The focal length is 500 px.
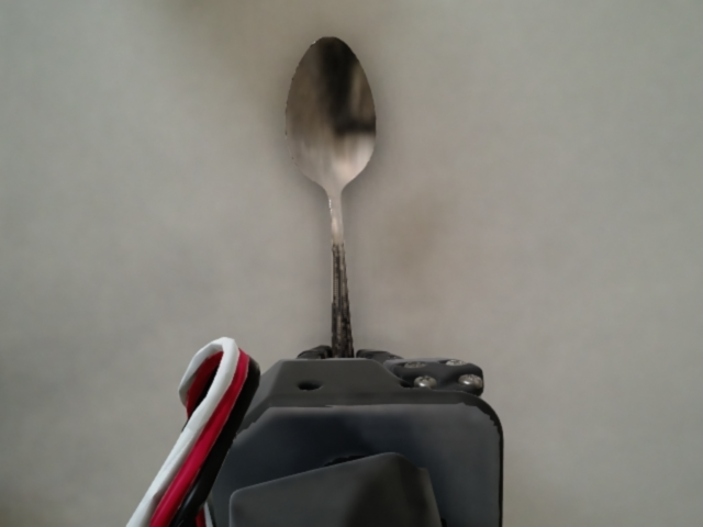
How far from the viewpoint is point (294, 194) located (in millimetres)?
216

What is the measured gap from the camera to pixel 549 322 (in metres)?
0.22

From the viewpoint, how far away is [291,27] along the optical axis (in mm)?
204

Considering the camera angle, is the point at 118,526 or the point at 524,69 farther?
the point at 118,526

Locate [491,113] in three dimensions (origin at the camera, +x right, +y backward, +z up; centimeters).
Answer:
(5.8, -20.7, 6.2)

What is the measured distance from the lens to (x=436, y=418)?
3.84 inches

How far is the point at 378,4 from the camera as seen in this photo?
201mm

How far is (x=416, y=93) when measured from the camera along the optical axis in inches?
8.14

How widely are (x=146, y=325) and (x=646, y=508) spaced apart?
0.813ft

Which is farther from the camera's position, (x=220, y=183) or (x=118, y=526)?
(x=118, y=526)

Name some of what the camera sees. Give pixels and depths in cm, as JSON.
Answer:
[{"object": "silver spoon", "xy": [324, 111], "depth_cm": 17.7}]

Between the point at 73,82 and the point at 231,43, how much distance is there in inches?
2.74

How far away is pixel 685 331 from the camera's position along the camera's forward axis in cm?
22.0

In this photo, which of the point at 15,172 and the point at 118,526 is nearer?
the point at 15,172

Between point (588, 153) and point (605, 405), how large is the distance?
0.11 m

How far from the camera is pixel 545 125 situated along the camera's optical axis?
20.7 centimetres

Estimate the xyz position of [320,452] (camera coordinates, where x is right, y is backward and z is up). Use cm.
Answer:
(-0.6, -9.8, -3.7)

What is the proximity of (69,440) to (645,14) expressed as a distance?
31.4 cm
